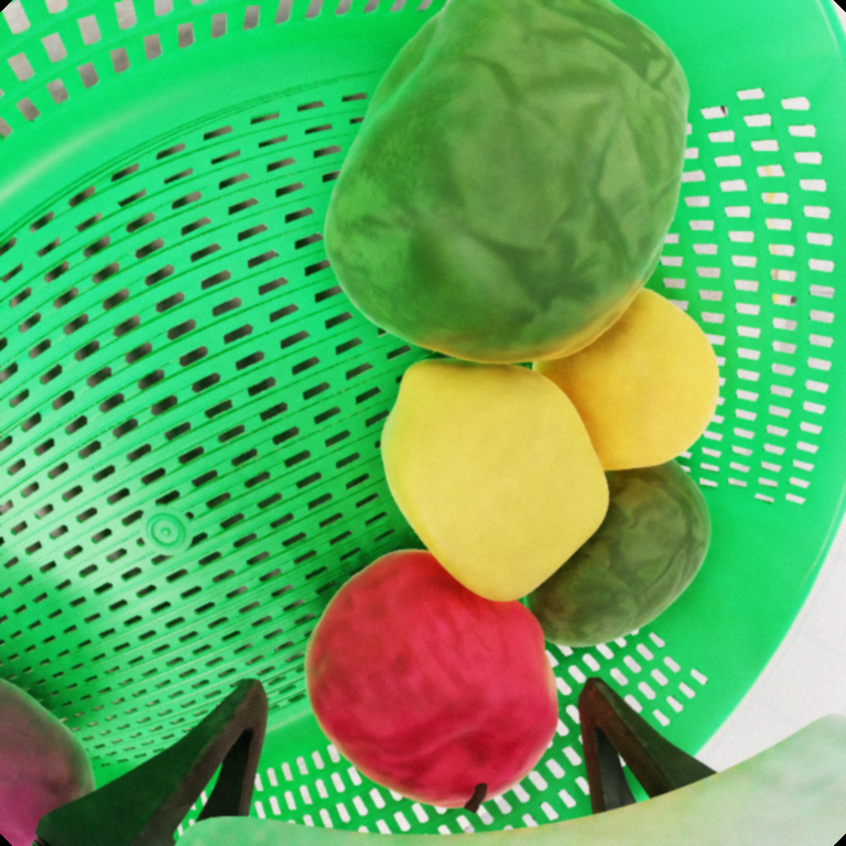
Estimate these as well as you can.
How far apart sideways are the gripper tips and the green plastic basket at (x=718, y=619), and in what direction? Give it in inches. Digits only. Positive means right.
+4.6

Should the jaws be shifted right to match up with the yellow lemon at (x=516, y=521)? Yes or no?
Yes

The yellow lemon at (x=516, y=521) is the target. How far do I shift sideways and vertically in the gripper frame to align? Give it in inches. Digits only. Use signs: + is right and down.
+0.8, -2.4

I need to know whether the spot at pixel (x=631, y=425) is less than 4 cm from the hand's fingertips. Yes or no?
No

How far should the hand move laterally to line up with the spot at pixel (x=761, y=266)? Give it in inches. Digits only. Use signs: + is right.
+3.7

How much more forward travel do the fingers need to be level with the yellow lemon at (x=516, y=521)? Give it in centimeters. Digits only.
0.7

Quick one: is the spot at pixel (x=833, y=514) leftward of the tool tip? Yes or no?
No

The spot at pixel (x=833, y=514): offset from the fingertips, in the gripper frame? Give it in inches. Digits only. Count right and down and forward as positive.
+5.6, -2.0, +0.2

